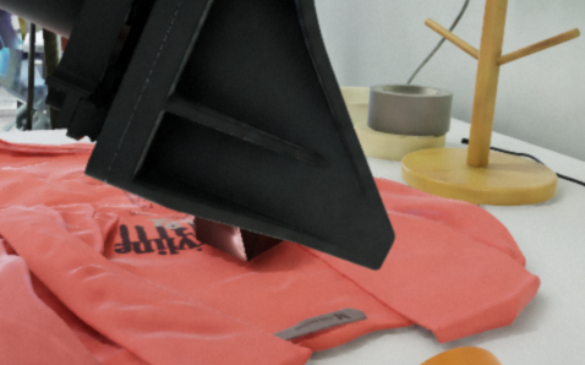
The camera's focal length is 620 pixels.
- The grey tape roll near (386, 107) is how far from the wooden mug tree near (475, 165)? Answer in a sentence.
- The distance separating the wooden mug tree near (475, 165) and the grey tape roll near (386, 107) is roughly 5.5 inches.
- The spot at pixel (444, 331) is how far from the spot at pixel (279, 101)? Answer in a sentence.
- Measured in 3D, the distance from the spot at pixel (279, 101) to the spot at pixel (444, 331) is 8.8 inches.
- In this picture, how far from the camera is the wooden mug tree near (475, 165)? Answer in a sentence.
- The depth at the wooden mug tree near (475, 165) is 25.3 inches.
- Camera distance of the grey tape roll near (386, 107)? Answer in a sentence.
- The distance between the lens and the grey tape roll near (386, 107) is 28.9 inches.
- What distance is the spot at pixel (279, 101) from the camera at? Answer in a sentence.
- The camera sees the spot at pixel (279, 101) at a depth of 6.5 inches.
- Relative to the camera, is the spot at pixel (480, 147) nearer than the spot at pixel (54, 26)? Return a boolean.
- False
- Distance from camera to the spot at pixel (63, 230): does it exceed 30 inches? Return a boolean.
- False
